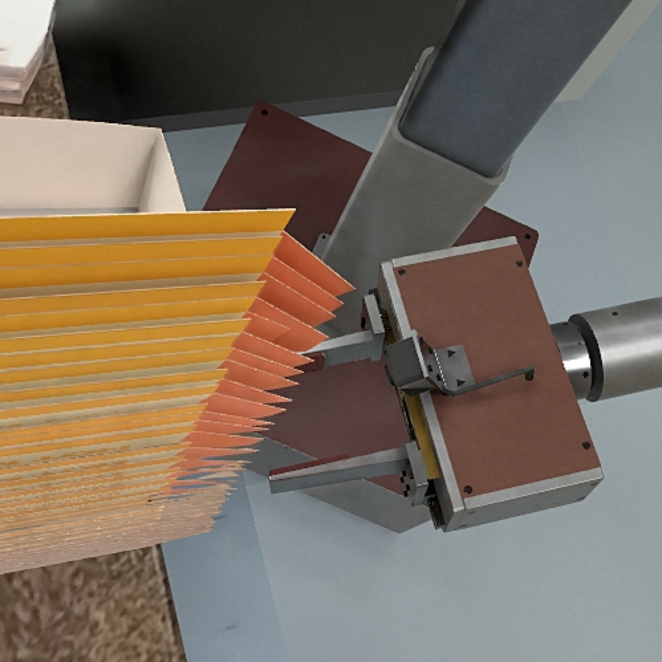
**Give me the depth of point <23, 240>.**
around 281 mm

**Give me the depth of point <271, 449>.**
around 1502 mm

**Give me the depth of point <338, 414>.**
around 1495 mm

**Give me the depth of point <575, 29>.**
around 799 mm

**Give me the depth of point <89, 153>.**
around 464 mm

